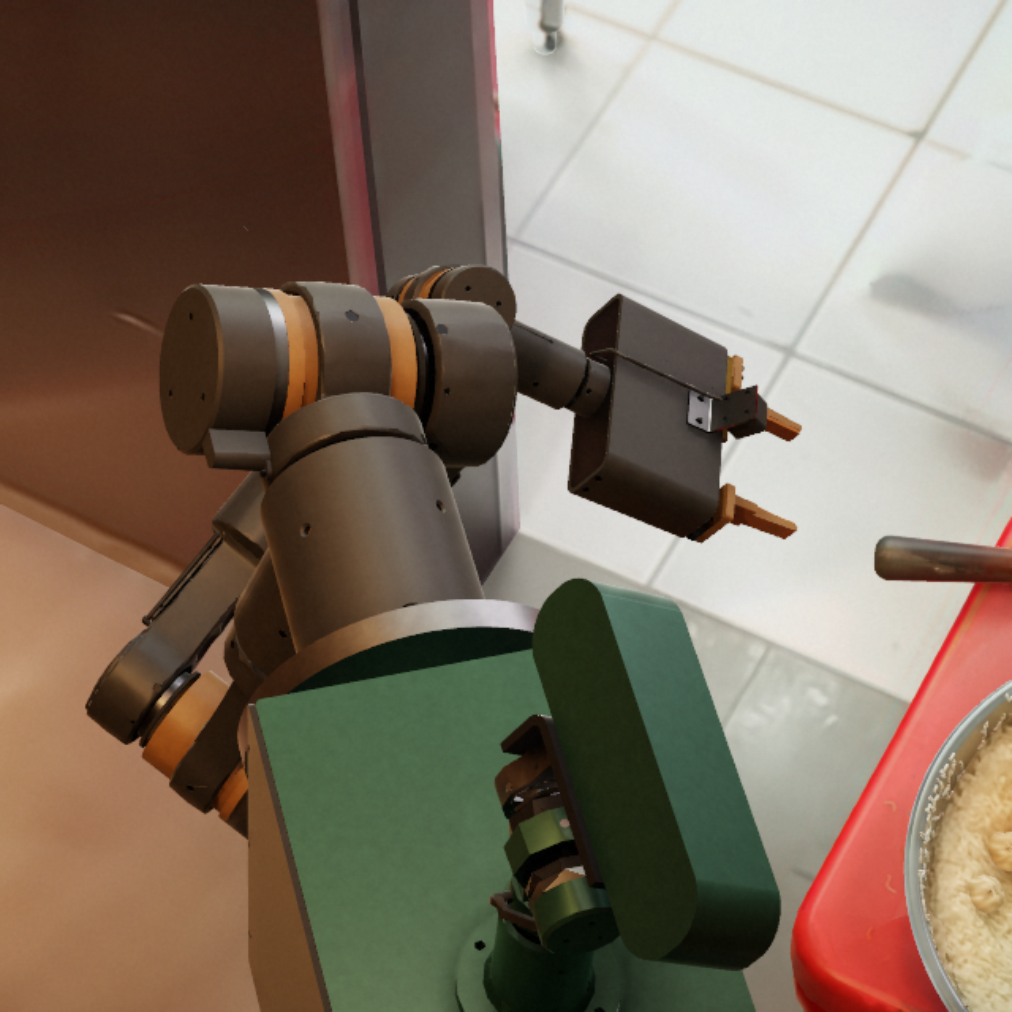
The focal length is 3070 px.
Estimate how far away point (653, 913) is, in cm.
107.8
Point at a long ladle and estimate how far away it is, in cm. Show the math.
Location: (979, 560)
Endpoints: (941, 581), (945, 540)
Size in pixels = sqrt((945 - 941)^2 + (581 - 540)^2) = 41 px
True size: about 2.8 cm
Depth = focal length * true size / size in pixels = 3070 * 2.8 / 41 = 209.7 cm
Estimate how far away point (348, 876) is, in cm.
126.9
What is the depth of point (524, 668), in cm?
133.5
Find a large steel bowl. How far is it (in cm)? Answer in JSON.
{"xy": [932, 799], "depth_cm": 191.7}
